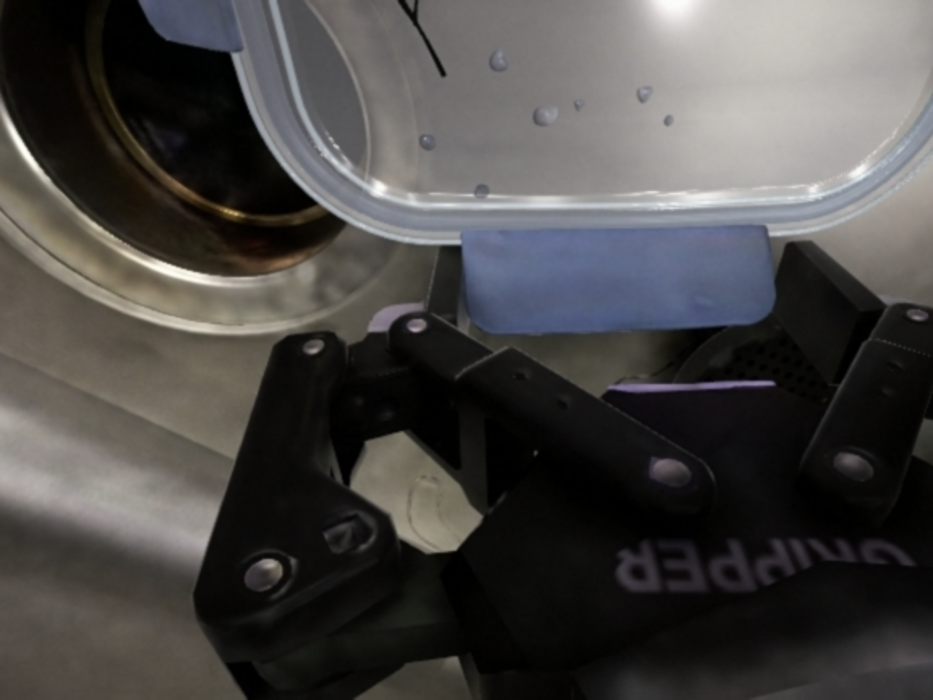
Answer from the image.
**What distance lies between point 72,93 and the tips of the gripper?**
0.160 m.

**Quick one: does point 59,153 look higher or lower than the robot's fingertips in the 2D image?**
Higher.

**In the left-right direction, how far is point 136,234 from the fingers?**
0.139 m left.

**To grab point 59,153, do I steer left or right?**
Left.

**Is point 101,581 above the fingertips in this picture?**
No.

